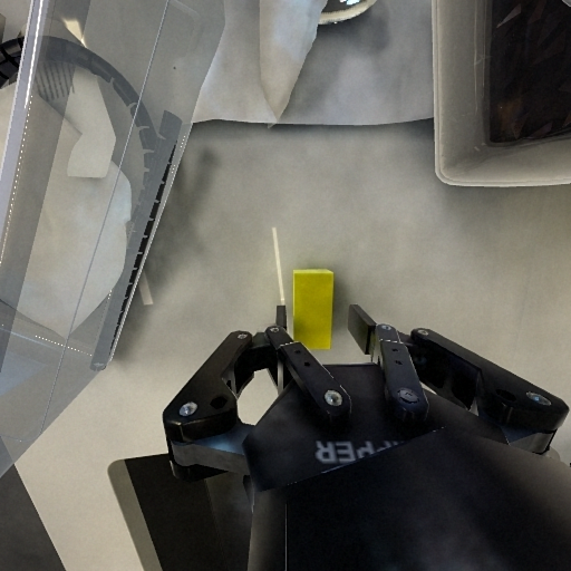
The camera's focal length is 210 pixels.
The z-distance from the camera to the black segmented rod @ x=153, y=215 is 5.7 inches.
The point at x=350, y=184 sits 6.5 inches from the camera.
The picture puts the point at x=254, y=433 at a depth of 2.6 inches.
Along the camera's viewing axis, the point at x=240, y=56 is 5.6 inches out.
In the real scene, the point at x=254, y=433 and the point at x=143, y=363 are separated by 6.9 inches, point to point.
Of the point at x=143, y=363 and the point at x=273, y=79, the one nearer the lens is the point at x=273, y=79.
